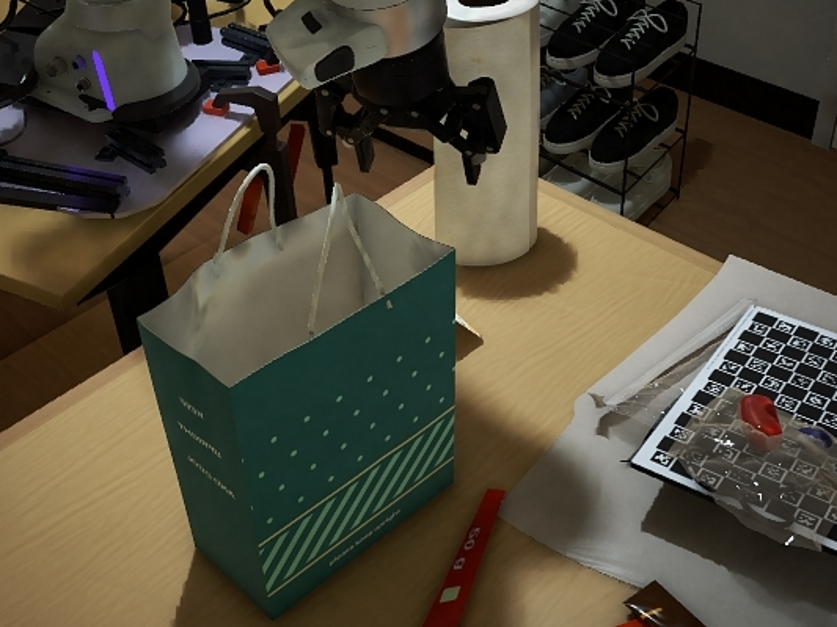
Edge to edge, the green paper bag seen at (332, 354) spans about 0.293 meters.
